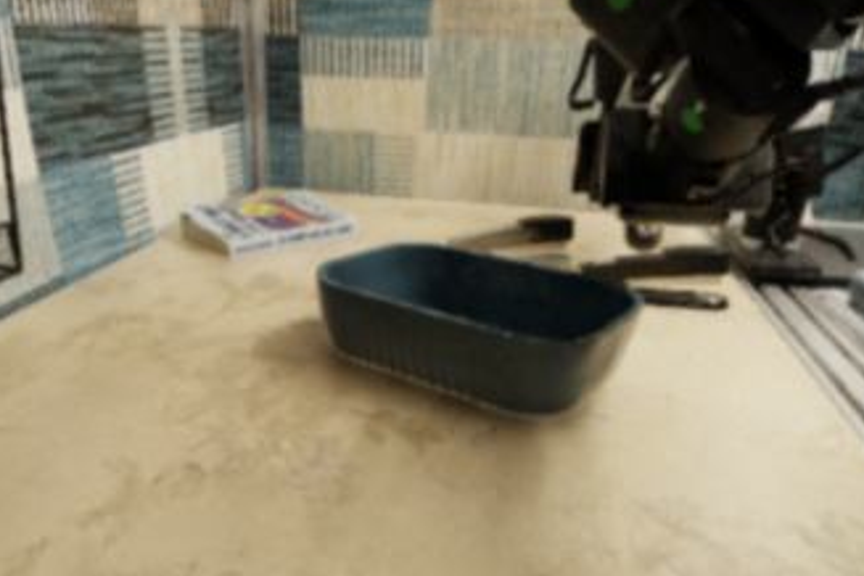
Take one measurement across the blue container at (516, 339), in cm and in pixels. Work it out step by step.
Physical size ≈ 23.3 cm
Opposite edges: (317, 291), (620, 361)
Size in pixels = √((620 − 317)² + (361 − 291)²) = 311 px
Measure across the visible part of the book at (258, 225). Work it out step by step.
Physical size ≈ 22.0 cm
Opposite edges: (182, 234), (351, 215)
Size in pixels = √((351 − 182)² + (234 − 215)²) = 170 px
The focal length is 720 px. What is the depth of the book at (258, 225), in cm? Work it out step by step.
Depth = focal length × physical size / size in pixels = 720 × 22.0 / 170 = 93.2 cm
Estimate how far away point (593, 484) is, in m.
0.434
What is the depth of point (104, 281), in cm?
76.1
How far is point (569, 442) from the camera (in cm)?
47.9
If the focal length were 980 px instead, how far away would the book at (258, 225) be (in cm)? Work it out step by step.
Depth = focal length × physical size / size in pixels = 980 × 22.0 / 170 = 126.8 cm
